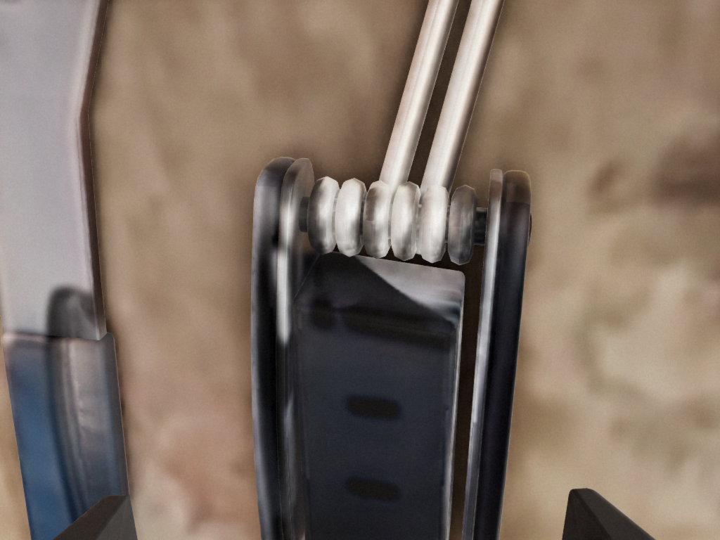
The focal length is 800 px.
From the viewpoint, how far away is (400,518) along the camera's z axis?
133 mm

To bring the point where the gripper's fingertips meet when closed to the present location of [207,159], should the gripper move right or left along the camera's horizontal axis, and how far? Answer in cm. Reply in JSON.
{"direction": "left", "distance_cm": 2.5}

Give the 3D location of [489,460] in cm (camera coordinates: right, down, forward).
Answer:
(2.0, 2.9, 12.1)

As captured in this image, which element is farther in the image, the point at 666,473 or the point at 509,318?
the point at 666,473

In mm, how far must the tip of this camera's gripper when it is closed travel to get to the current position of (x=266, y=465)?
25

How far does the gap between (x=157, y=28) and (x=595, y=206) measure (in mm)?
78

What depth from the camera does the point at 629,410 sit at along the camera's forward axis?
0.474 ft

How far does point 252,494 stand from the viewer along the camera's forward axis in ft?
0.549

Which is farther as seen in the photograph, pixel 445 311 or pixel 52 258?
pixel 52 258

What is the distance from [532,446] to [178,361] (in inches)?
2.77

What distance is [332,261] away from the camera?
134mm

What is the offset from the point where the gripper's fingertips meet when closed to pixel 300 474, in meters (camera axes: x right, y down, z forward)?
(-0.009, 0.001, 0.030)

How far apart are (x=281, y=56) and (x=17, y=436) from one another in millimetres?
95

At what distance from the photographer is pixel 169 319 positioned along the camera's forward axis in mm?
154

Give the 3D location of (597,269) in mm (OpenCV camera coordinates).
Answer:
(40, 0, 135)

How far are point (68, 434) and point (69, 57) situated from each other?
75 mm

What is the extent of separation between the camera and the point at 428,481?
129 mm

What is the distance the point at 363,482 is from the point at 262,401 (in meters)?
0.022

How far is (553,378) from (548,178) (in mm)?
38

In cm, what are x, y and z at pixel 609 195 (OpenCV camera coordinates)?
(4.0, -1.2, 13.0)

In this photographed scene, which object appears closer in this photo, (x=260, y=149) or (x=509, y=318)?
(x=509, y=318)

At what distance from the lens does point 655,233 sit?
5.16 inches

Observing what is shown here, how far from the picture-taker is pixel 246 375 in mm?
156

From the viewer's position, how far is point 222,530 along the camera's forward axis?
0.566 feet
